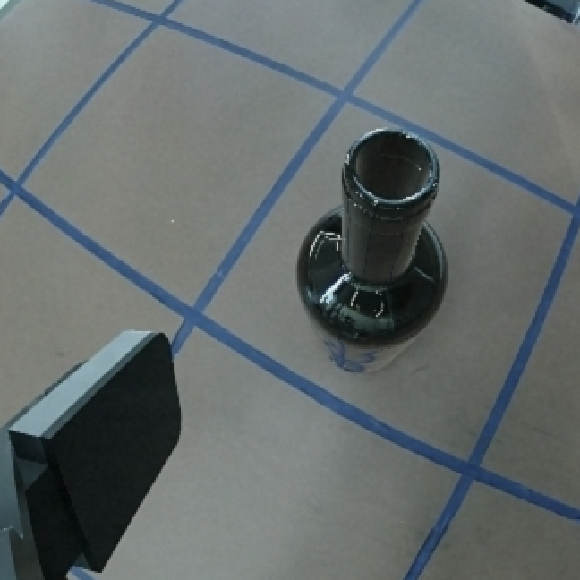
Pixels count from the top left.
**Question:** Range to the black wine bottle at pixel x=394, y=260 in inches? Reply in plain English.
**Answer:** The depth of the black wine bottle at pixel x=394, y=260 is 6.7 inches.

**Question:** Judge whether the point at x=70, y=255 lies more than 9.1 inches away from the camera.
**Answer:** Yes.

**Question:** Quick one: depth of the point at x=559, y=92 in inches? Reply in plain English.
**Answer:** The z-distance from the camera to the point at x=559, y=92 is 16.3 inches.

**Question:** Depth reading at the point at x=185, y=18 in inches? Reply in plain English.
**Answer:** The point at x=185, y=18 has a depth from the camera of 19.0 inches.

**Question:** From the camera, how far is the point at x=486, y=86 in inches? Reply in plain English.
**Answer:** From where the picture was taken, the point at x=486, y=86 is about 16.7 inches away.

